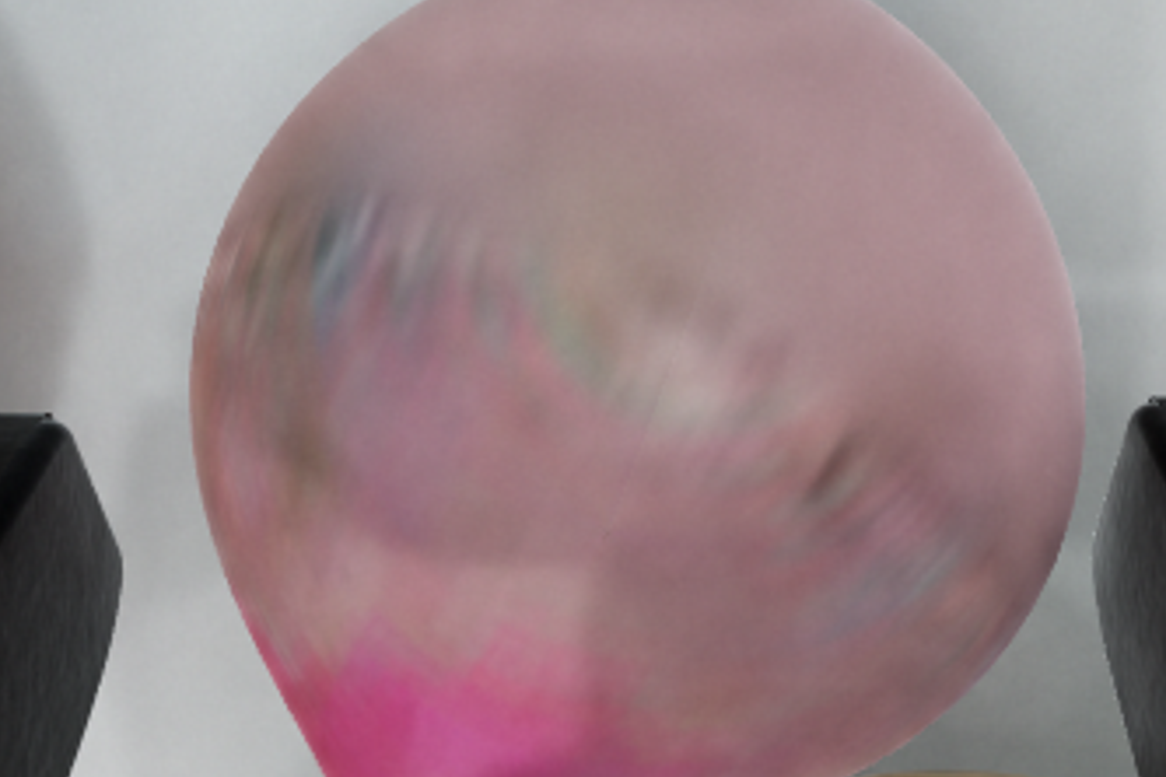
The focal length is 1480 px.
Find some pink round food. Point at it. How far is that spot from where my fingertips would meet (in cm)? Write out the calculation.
Where the fingertips would meet: pixel (604, 483), depth ≈ 12.8 cm
Pink round food: pixel (568, 470), depth ≈ 9.5 cm
Forward = object depth − fingertip depth = 9.5 − 12.8 = -3.3 cm
Right of the fingertips ≈ -0.1 cm
Down from the fingertips ≈ -0.4 cm
Total distance = √(forward² + right² + down²) = √((-3.3)² + (-0.1)² + (-0.4)²) = 3.3 cm
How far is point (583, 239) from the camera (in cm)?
9.5
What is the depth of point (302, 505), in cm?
10.3
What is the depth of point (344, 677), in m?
0.106
